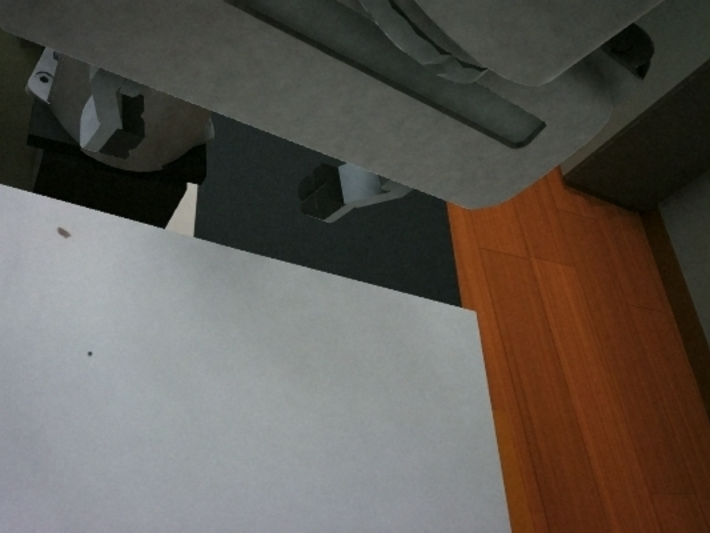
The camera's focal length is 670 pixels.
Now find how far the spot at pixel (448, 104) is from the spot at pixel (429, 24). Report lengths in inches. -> I get 2.1 in.
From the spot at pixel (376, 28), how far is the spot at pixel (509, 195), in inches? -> Just about 4.4 in.
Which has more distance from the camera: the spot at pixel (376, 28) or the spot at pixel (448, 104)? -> It's the spot at pixel (448, 104).
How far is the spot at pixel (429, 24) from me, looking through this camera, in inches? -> Roughly 6.6 in from the viewpoint.
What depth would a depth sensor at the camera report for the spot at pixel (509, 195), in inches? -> About 10.8 in.
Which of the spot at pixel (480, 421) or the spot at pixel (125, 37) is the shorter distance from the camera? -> It's the spot at pixel (125, 37).
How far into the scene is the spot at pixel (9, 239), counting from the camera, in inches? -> Roughly 19.7 in from the viewpoint.
